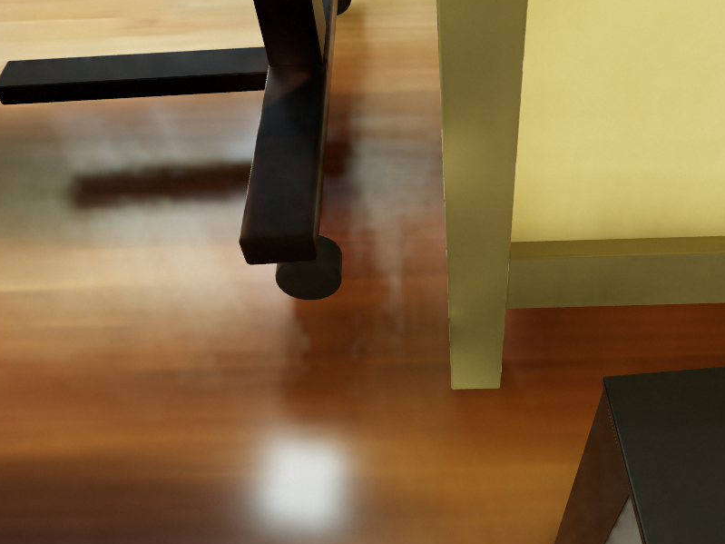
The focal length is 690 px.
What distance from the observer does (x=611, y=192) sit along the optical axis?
0.509 metres

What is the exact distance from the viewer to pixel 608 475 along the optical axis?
1.173 ft

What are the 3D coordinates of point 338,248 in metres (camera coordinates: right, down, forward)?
(-0.024, -0.026, 0.774)

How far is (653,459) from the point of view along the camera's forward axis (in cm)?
31.8

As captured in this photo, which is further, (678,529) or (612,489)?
(612,489)

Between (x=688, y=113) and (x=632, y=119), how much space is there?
0.037m

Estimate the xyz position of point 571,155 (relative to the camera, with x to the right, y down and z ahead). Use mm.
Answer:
(151, -84, 483)

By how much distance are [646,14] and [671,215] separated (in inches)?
7.24

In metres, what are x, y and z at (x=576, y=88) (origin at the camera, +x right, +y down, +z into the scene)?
(0.141, -0.120, 0.439)

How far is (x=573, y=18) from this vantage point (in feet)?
1.317

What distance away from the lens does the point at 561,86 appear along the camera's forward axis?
43.9cm

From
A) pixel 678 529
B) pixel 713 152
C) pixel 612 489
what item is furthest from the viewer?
pixel 713 152

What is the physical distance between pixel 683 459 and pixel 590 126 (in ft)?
0.788

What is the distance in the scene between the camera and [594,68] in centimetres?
42.6

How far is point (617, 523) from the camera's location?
35.1 cm

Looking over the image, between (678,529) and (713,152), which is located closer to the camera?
(678,529)

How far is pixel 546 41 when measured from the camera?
1.360ft

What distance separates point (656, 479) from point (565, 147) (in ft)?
0.818

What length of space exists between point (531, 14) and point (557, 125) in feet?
0.287

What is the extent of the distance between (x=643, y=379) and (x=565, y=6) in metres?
0.219

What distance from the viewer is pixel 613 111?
0.450m

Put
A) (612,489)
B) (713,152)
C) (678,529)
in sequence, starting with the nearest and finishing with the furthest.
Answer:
(678,529) → (612,489) → (713,152)
